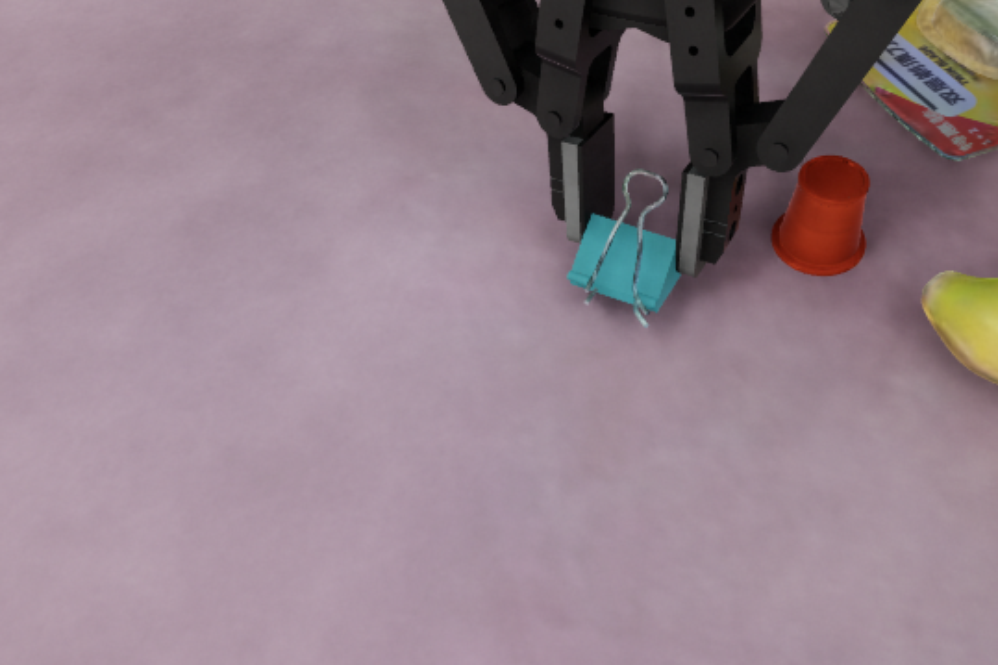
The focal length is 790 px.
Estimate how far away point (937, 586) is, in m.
0.19
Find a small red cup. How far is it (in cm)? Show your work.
Location: (835, 223)
Edges: (816, 275), (823, 155)
Apparent size = √((823 − 816)² + (275 − 155)²) = 120 px
Physical size ≈ 3.8 cm
Distance = focal length × physical size ÷ apparent size = 790 × 3.8 ÷ 120 = 25.0 cm
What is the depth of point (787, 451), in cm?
21.8
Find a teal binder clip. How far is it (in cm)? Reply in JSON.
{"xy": [632, 267], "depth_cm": 23.7}
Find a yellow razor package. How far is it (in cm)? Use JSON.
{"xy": [952, 45], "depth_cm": 31.7}
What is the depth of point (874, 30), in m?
0.17
